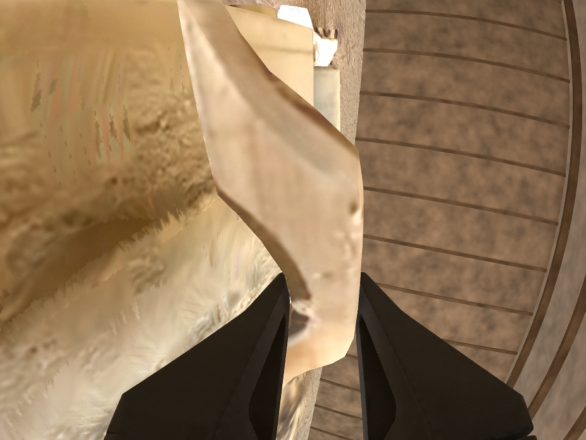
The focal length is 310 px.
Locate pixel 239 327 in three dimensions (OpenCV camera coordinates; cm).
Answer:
(-1.2, 2.5, 6.8)

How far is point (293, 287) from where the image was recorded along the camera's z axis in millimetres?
96

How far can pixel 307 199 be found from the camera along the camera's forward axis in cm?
7.4

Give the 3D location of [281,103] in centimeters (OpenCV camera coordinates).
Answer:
(-0.3, -2.6, 6.6)

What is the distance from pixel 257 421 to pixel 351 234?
6.3 cm

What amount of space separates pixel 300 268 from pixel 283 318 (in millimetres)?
23

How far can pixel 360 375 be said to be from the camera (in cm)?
9.3

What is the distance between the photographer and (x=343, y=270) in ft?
0.285

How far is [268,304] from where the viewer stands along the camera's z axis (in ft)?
0.266

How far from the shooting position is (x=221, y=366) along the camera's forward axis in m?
0.053

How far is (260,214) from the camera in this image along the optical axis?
7.9cm

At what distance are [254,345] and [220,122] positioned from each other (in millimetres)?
49

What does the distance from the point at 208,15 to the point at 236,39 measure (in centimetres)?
1.0

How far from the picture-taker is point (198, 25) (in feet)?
0.169

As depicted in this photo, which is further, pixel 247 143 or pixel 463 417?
pixel 247 143

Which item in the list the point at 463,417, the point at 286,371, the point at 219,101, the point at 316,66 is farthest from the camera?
the point at 316,66

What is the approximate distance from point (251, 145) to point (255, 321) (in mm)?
41

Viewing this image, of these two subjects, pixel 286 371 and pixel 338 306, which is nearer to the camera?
pixel 338 306

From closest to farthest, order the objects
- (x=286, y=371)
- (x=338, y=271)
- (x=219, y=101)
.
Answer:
(x=219, y=101)
(x=338, y=271)
(x=286, y=371)

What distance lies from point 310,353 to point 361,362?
1.44 inches

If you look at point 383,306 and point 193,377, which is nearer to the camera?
point 193,377

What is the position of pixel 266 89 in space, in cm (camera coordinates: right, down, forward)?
(-0.6, -3.0, 6.6)

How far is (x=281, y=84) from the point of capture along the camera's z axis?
7.3 centimetres
